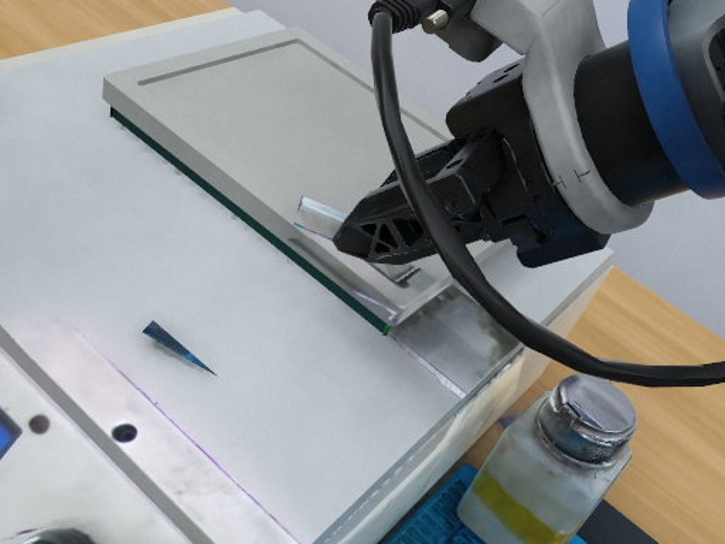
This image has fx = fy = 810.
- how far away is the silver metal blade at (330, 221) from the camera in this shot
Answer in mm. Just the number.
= 328
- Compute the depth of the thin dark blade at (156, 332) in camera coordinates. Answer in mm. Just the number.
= 320
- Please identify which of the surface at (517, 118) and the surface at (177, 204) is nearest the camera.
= surface at (517, 118)
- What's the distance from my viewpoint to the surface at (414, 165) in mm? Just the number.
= 168
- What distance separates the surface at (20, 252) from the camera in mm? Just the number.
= 340
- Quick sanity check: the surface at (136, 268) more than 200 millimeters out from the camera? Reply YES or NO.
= YES
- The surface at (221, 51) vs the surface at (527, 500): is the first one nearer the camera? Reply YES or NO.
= NO
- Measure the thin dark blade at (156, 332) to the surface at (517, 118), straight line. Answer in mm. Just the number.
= 165
